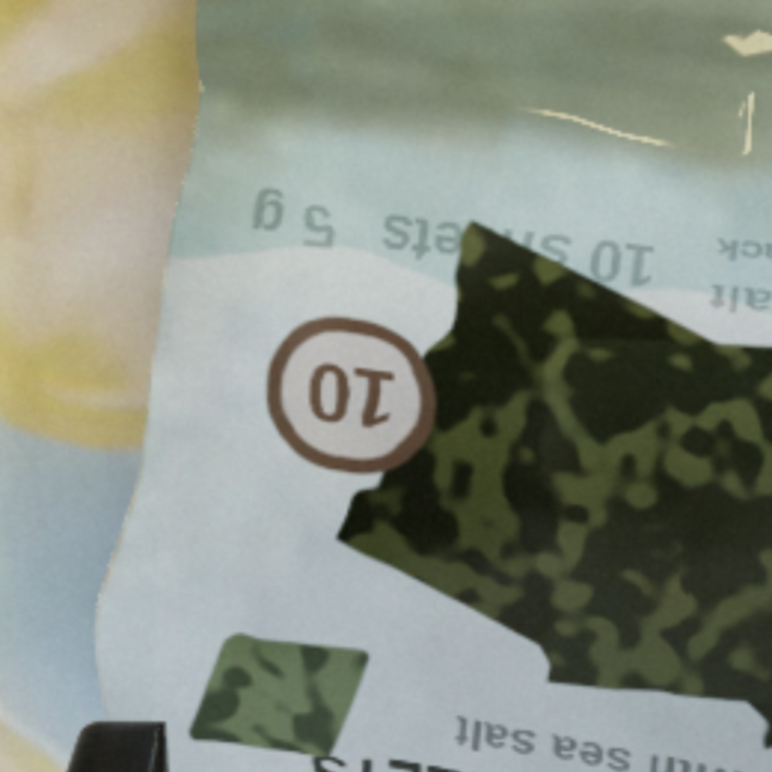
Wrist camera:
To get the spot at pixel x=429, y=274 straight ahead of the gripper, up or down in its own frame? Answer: Up
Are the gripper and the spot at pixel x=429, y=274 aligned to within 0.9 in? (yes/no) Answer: No
